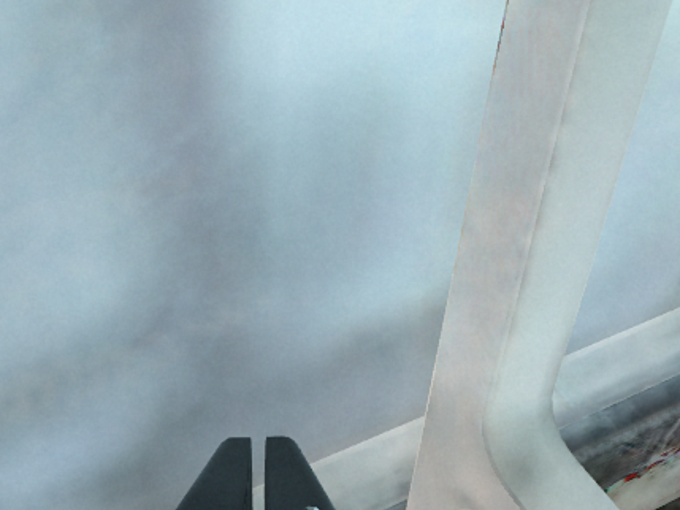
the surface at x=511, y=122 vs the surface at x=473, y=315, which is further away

the surface at x=473, y=315

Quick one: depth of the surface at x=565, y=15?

approximately 12.4 cm

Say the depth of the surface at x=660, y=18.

approximately 12.7 cm

